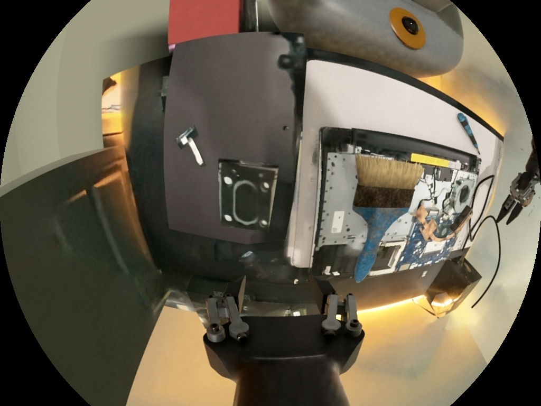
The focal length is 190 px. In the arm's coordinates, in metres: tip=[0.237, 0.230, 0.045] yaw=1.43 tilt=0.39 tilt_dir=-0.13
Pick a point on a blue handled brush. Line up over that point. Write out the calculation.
Blue handled brush: at (379, 199)
Going straight down, the gripper lands at: (276, 239)
Error right in the image ≈ 0.138 m
Error up in the image ≈ 0.069 m
Image right, in the arm's axes = (cos(yaw), sin(yaw)) = (cos(1.43), sin(1.43)) = (0.140, 0.990)
Image up, in the arm's axes = (-sin(yaw), cos(yaw)) = (-0.990, 0.140)
Move = error right × image right + error up × image up = 0.138 × (0.140, 0.990) + 0.069 × (-0.990, 0.140) = (-0.049, 0.146) m
New position = tip + move = (0.237, 0.230) + (-0.049, 0.146) = (0.188, 0.376) m
Distance to move = √((-0.049)² + 0.146²) = 0.154 m
Lined up to begin with (within 0.02 m)? 0.154 ≥ 0.02, so no
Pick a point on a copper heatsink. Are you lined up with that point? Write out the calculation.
Copper heatsink: at (465, 215)
Going straight down, the gripper lands at: (276, 239)
Error right in the image ≈ 0.384 m
Error up in the image ≈ 0.037 m
Image right, in the arm's axes = (cos(yaw), sin(yaw)) = (cos(1.43), sin(1.43)) = (0.140, 0.990)
Image up, in the arm's axes = (-sin(yaw), cos(yaw)) = (-0.990, 0.140)
Move = error right × image right + error up × image up = 0.384 × (0.140, 0.990) + 0.037 × (-0.990, 0.140) = (0.017, 0.385) m
New position = tip + move = (0.237, 0.230) + (0.017, 0.385) = (0.254, 0.615) m
Distance to move = √(0.017² + 0.385²) = 0.385 m
Lined up (within 0.02 m)? 0.385 ≥ 0.02, so no
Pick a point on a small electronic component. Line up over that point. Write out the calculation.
Small electronic component: at (193, 132)
Going straight down, the gripper lands at: (276, 239)
Error right in the image ≈ -0.098 m
Error up in the image ≈ 0.151 m
Image right, in the arm's axes = (cos(yaw), sin(yaw)) = (cos(1.43), sin(1.43)) = (0.140, 0.990)
Image up, in the arm's axes = (-sin(yaw), cos(yaw)) = (-0.990, 0.140)
Move = error right × image right + error up × image up = -0.098 × (0.140, 0.990) + 0.151 × (-0.990, 0.140) = (-0.163, -0.076) m
New position = tip + move = (0.237, 0.230) + (-0.163, -0.076) = (0.074, 0.154) m
Distance to move = √((-0.163)² + (-0.076)²) = 0.180 m
Lined up to begin with (within 0.02 m)? 0.180 ≥ 0.02, so no
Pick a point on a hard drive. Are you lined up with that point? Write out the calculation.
Hard drive: at (236, 180)
Going straight down, the gripper lands at: (276, 239)
Error right in the image ≈ -0.049 m
Error up in the image ≈ 0.091 m
Image right, in the arm's axes = (cos(yaw), sin(yaw)) = (cos(1.43), sin(1.43)) = (0.140, 0.990)
Image up, in the arm's axes = (-sin(yaw), cos(yaw)) = (-0.990, 0.140)
Move = error right × image right + error up × image up = -0.049 × (0.140, 0.990) + 0.091 × (-0.990, 0.140) = (-0.097, -0.036) m
New position = tip + move = (0.237, 0.230) + (-0.097, -0.036) = (0.140, 0.194) m
Distance to move = √((-0.097)² + (-0.036)²) = 0.103 m
Lined up (within 0.02 m)? 0.103 ≥ 0.02, so no
